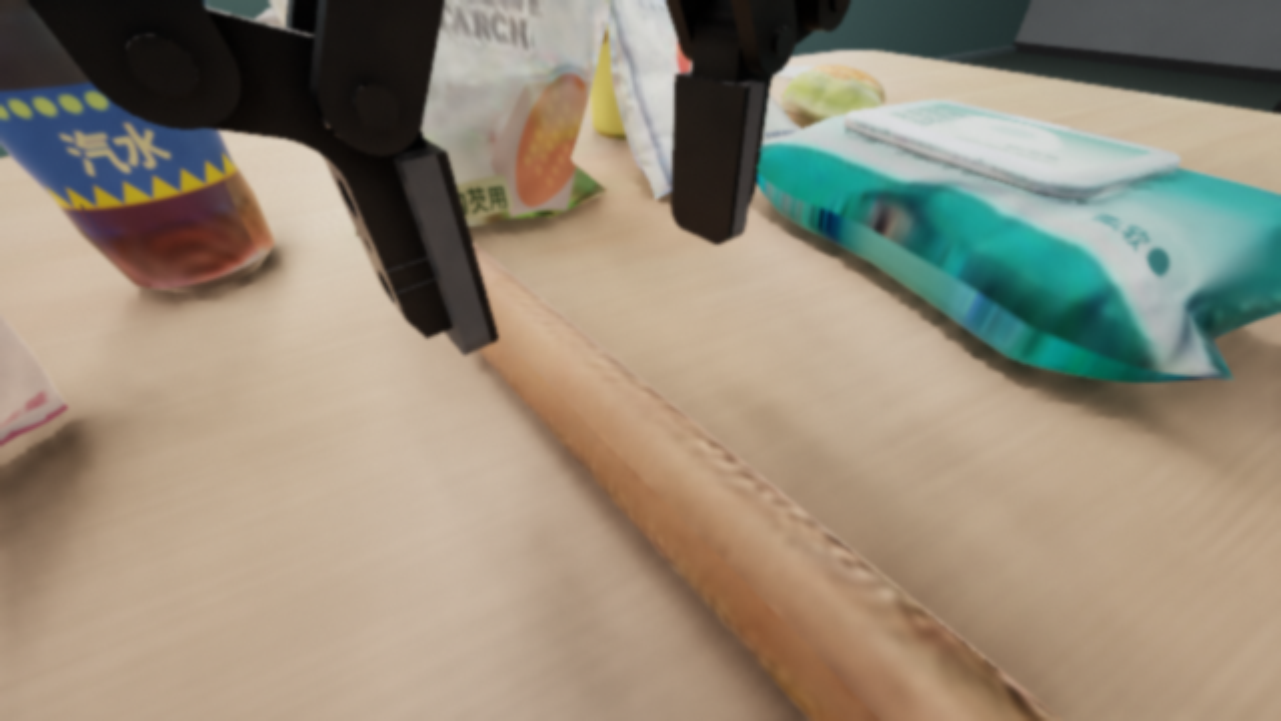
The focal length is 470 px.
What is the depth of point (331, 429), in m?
0.150
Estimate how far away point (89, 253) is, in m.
0.250
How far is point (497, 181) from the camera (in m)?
0.235
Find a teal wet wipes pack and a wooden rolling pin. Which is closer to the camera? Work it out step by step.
Teal wet wipes pack: pixel (1067, 237), depth ≈ 13.5 cm
Wooden rolling pin: pixel (725, 531), depth ≈ 9.1 cm
Compare the depths: 9.1 < 13.5
Closer to the camera: wooden rolling pin
